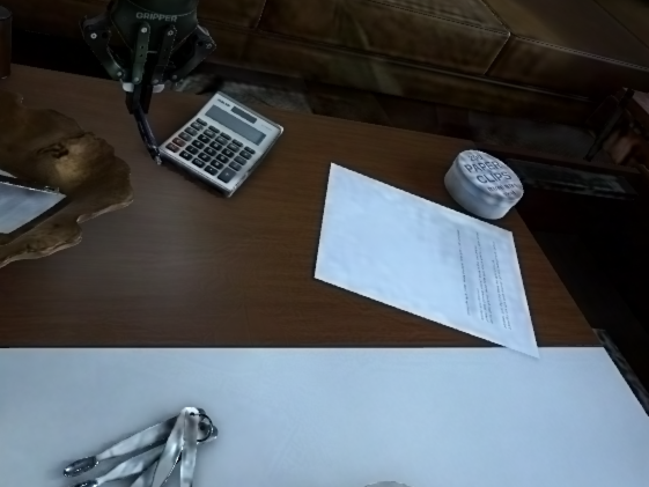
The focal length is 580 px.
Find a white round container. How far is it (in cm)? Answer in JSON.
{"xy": [478, 209], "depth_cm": 81.4}
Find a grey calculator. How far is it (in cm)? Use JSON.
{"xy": [218, 140], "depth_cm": 71.1}
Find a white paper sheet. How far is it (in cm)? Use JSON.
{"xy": [469, 287], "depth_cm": 70.6}
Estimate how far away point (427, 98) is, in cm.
146.8
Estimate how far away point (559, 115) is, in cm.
162.7
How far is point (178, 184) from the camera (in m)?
0.659
